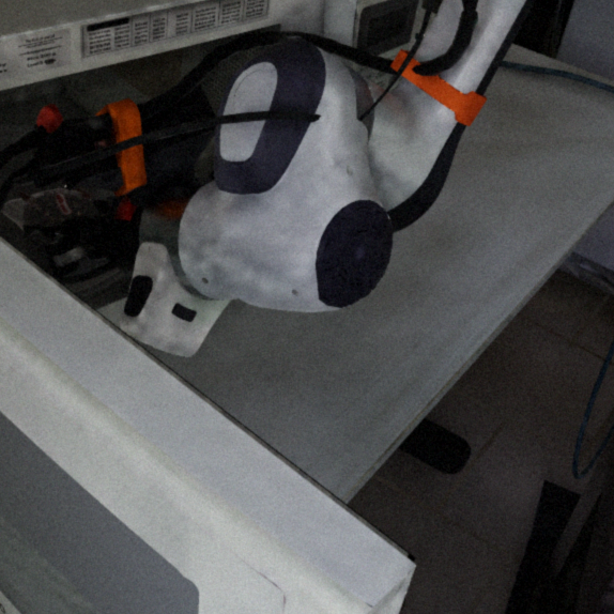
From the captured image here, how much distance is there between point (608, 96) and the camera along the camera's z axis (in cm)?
137.7

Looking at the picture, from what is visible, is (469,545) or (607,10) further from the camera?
(607,10)

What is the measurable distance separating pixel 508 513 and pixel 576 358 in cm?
51.4

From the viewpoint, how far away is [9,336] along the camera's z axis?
38.4 centimetres

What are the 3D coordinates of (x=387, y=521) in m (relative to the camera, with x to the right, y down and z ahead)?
(0.146, 0.387, 1.661)

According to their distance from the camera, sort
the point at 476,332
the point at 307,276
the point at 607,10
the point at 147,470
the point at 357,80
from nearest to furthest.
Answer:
the point at 147,470 → the point at 307,276 → the point at 357,80 → the point at 476,332 → the point at 607,10

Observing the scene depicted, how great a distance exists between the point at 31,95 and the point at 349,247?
596 millimetres

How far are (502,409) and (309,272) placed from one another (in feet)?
4.705

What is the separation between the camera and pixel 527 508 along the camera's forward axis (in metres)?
1.727

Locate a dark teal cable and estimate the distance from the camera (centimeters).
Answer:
[583,472], 167.6 centimeters

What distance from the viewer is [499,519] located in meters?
1.698

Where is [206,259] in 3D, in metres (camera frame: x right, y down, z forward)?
(-0.068, -0.032, 0.630)

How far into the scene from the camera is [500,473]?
1.786m

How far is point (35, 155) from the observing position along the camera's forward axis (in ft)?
2.065

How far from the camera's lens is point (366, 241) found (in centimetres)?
58.5

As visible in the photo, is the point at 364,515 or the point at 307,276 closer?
the point at 307,276

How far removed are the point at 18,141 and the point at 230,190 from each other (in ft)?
0.460

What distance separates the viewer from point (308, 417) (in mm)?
795
